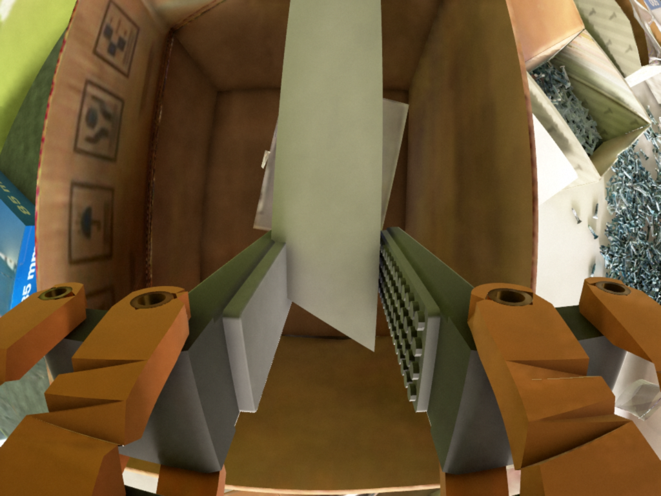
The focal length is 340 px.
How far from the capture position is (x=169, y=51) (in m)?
0.220

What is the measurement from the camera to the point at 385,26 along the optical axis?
0.226m

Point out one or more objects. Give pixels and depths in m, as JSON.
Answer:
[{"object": "clear plastic bag", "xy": [634, 402], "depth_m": 0.286}]

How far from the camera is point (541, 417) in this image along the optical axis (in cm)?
1.8

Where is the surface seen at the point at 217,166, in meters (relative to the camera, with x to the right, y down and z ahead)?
(-0.119, -0.086, 0.341)

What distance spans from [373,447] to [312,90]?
0.494ft

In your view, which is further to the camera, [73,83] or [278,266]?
[73,83]

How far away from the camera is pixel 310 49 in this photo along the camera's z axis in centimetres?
9.4

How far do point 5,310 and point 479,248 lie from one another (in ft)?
1.693

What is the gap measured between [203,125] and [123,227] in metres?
0.173

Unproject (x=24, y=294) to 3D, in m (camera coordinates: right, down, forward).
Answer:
(-0.409, 0.063, 0.325)

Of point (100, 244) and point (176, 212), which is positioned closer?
point (100, 244)

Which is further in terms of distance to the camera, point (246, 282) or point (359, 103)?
point (359, 103)

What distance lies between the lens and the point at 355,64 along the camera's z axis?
9.4 cm

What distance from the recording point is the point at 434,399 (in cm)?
4.9

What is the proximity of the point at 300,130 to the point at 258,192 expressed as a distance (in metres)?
0.254

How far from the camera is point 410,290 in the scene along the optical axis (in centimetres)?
6.2

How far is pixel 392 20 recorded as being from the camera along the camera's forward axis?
21.8 centimetres
